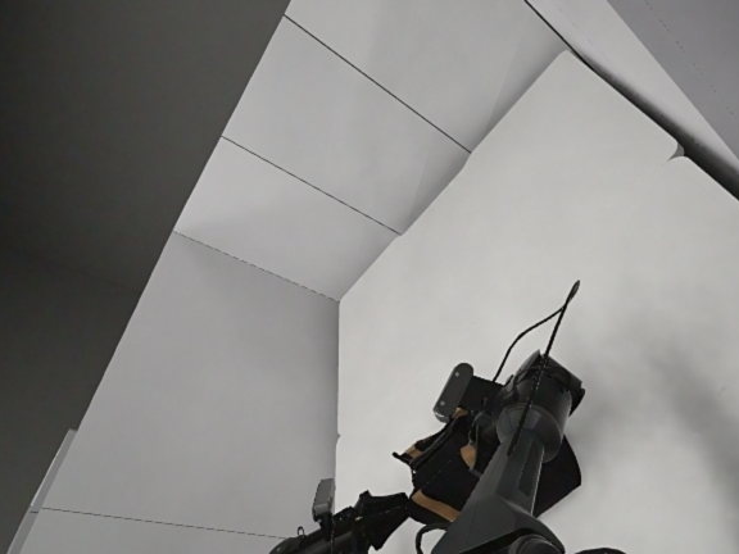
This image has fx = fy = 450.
Let me know the depth of the point at (439, 80).
1) 0.56m
2) 1.94m
3) 1.28m
4) 0.84m
3) 1.28m
Please report the distance between the lens and the point at (235, 343).
1) 2.45m
2) 1.45m
2) 1.45m
If I'm looking through this camera, how far away is the point at (158, 345)?
1) 0.66m
2) 1.30m
3) 0.93m
2) 1.30m
How far apart, point to point, are the point at (439, 80) and the point at (235, 343)?
1) 0.10m
2) 1.01m
3) 0.21m
4) 0.46m
2) 1.01m
